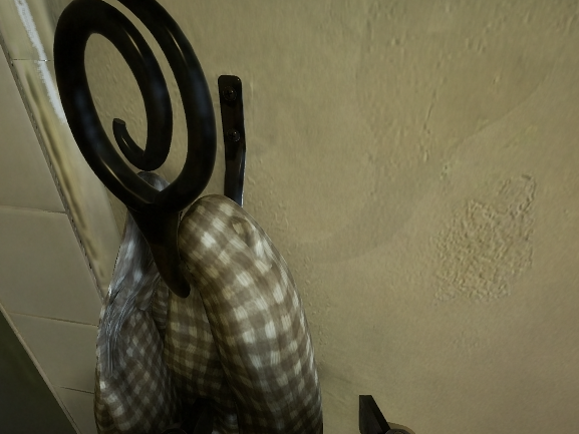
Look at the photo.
fingertip-nearest of point (85, 297), point (36, 268) = point (85, 297)
point (79, 329) distance along gripper axis = 82 millimetres
point (79, 329) lateral offset relative to the gripper = left 183 millimetres
